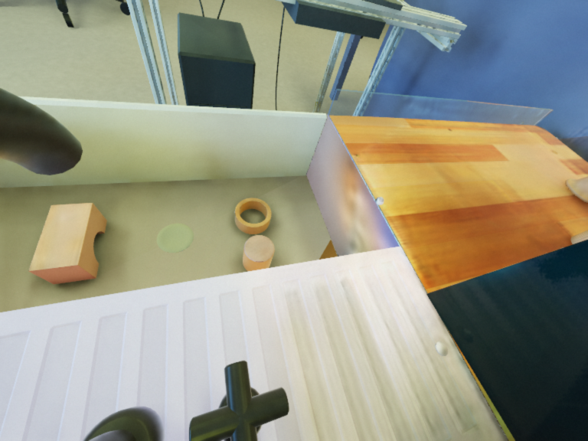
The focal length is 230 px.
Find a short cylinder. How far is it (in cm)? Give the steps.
Position in the image: (256, 248)
Endpoints: (243, 253), (273, 253)
Size in pixels = 273 − 243 = 30 px
Real size ≈ 2.8 cm
Distance = focal length × real size ÷ size in pixels = 230 × 2.8 ÷ 30 = 21.5 cm
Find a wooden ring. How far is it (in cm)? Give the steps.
Position in the image: (266, 211)
Endpoints: (253, 198), (253, 234)
Size in pixels = 234 − 198 = 36 px
Real size ≈ 4.1 cm
Distance = focal length × real size ÷ size in pixels = 230 × 4.1 ÷ 36 = 26.2 cm
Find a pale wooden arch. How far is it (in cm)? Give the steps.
Position in the image: (66, 259)
Endpoints: (60, 283), (75, 203)
Size in pixels = √((75 − 60)² + (283 − 203)²) = 81 px
Real size ≈ 6.7 cm
Distance = focal length × real size ÷ size in pixels = 230 × 6.7 ÷ 81 = 19.0 cm
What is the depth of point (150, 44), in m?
0.420
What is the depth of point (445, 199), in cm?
21.6
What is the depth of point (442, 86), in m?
0.595
